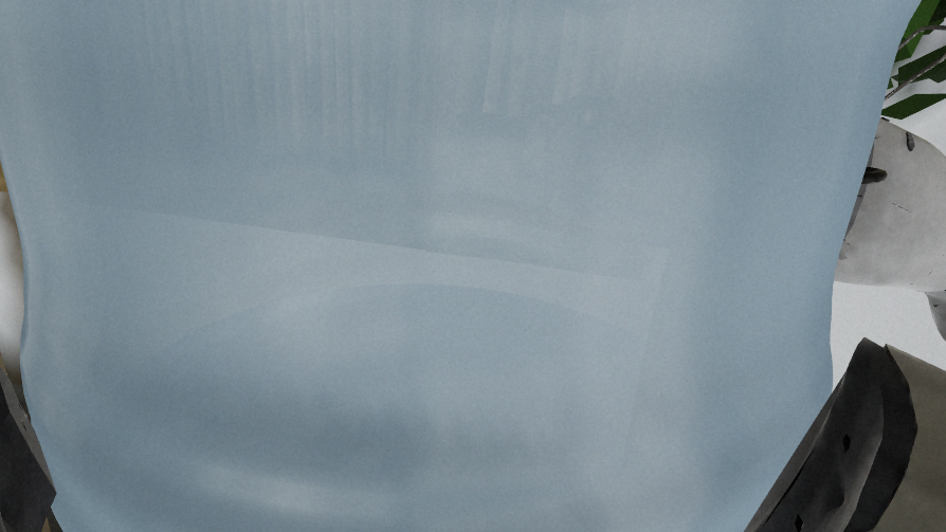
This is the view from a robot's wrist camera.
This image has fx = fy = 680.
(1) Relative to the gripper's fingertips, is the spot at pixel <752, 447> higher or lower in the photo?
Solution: lower
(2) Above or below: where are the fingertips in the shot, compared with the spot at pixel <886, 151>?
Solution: below
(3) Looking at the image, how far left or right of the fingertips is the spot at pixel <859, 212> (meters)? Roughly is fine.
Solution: 0.28 meters to the right
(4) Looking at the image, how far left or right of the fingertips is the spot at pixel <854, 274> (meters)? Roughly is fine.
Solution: 0.29 meters to the right
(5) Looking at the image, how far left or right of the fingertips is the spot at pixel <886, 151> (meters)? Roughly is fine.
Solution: 0.29 meters to the right
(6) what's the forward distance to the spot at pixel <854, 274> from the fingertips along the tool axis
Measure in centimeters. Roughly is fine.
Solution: 28 centimeters
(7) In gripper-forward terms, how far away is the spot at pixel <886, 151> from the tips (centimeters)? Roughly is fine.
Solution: 31 centimeters
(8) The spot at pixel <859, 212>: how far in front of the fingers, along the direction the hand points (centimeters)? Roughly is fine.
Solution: 29 centimeters
